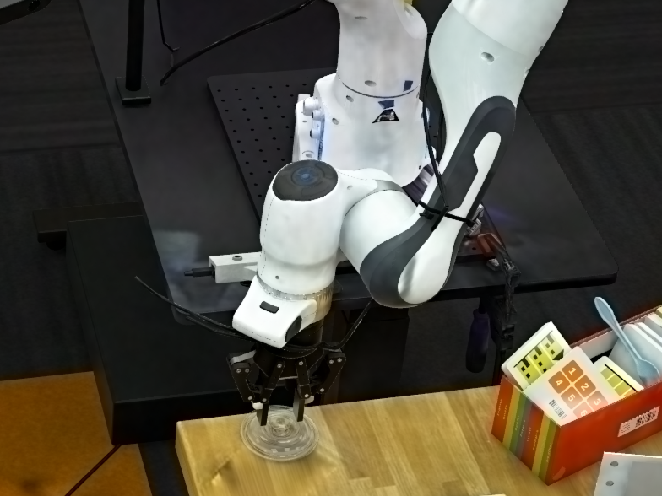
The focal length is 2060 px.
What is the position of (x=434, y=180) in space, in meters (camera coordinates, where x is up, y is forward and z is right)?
(0.073, 2.208, 0.110)

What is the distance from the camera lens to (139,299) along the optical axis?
360.8 cm

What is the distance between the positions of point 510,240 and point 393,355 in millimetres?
234

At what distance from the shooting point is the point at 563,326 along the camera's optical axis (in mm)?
3820

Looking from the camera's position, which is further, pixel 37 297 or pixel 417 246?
pixel 37 297

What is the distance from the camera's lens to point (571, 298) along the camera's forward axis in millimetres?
3887

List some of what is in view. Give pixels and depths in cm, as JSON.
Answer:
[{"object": "red box", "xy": [580, 436], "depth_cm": 243.2}]

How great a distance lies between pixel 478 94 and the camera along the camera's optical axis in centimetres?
218.7

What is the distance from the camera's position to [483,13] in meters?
2.178

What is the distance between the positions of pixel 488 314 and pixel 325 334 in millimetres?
1022

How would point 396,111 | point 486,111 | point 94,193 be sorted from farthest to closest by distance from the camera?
point 94,193
point 396,111
point 486,111

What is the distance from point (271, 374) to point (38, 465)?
1122mm

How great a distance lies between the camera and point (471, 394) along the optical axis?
2567 millimetres

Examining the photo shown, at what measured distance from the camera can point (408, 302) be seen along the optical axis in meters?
2.240

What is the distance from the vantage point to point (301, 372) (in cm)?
239.3

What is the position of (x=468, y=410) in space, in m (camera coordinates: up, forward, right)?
(-0.199, 2.544, 0.168)

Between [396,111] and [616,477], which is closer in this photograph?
[616,477]

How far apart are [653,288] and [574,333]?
0.221 metres
